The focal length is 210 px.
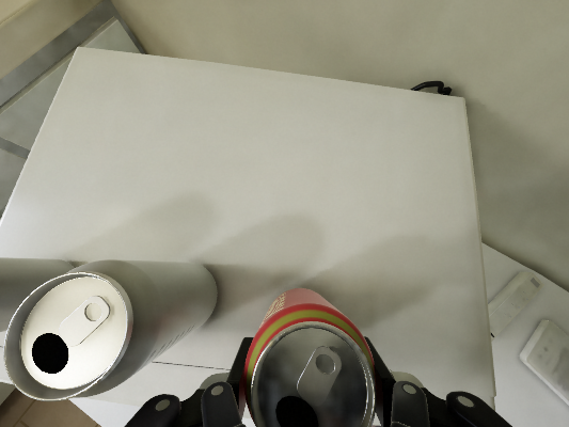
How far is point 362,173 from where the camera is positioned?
0.816 feet

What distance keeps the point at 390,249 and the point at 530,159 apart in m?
0.298

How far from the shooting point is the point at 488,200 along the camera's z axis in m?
0.421

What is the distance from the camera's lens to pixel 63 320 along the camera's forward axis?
106 mm

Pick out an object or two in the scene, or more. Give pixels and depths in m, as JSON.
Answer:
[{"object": "red soda can", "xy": [290, 360], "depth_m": 0.097}, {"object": "white power strip", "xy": [511, 298], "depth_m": 0.475}, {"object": "silver soda can", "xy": [138, 312], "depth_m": 0.109}]

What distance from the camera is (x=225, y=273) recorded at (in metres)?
0.223

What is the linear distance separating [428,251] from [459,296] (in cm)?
5.4

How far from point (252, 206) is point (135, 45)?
740mm

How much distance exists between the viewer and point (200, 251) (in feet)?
0.749

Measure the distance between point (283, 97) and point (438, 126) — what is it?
202 millimetres

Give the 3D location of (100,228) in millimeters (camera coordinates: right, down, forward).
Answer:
(-194, 17, 234)

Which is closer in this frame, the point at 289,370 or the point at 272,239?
the point at 289,370

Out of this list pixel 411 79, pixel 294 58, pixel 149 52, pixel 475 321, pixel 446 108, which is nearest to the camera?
pixel 475 321

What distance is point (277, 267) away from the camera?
224 millimetres

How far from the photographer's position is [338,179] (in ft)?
0.809

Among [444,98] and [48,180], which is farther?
[444,98]

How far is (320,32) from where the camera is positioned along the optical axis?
327mm

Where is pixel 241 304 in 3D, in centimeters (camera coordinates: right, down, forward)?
(-4.2, 9.3, 21.6)
